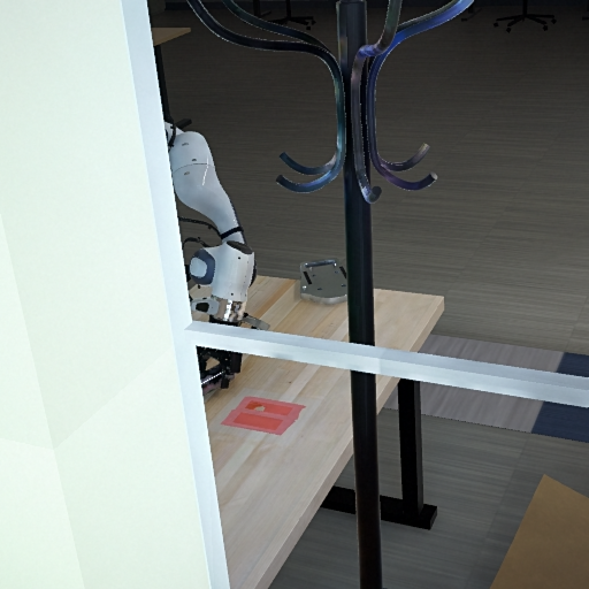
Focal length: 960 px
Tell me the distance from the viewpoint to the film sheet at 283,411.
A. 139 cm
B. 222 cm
B
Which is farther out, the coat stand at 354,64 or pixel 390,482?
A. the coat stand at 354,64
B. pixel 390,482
B
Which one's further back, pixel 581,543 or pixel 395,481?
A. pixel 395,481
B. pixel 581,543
A
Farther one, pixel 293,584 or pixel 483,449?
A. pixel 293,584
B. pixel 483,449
B
